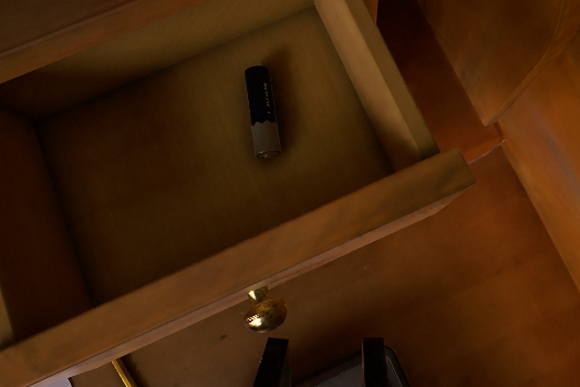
My hand camera: how far up or down to the yellow pencil from my aim? -> 15.4 centimeters down
Does reaching the yellow pencil mean moving the hand left or right? -> left
How much lateral travel brings the tool tip in line with the spot at (266, 91)? -> 3.8 centimeters to the left
What is the distance between the camera and the yellow pencil? -> 39.2 centimeters
how far in front of the tool tip is the spot at (266, 91), along the approach -> 12.4 centimeters
